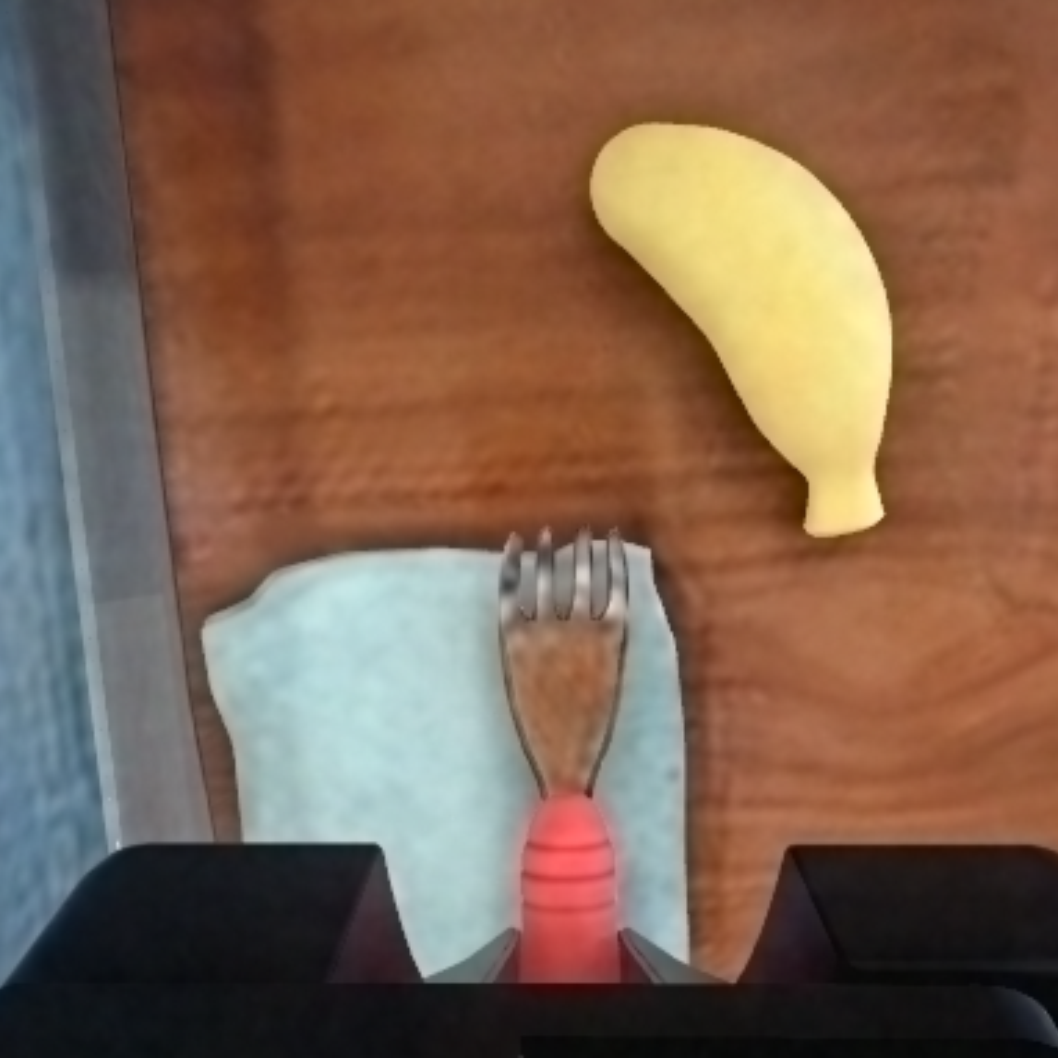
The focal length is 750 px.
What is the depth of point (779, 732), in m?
0.180
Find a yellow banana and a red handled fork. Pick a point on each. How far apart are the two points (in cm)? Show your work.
Yellow banana: at (768, 281), depth ≈ 14.3 cm
Red handled fork: at (541, 688), depth ≈ 14.8 cm
Offset across the image ≈ 9.0 cm
Depth offset = 14.8 - 14.3 = 0.5 cm
Straight-line distance = √(offset across the image² + depth offset²) = √(9.0² + 0.5²) = 9.0 cm
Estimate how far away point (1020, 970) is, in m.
0.042
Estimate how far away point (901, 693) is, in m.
0.180
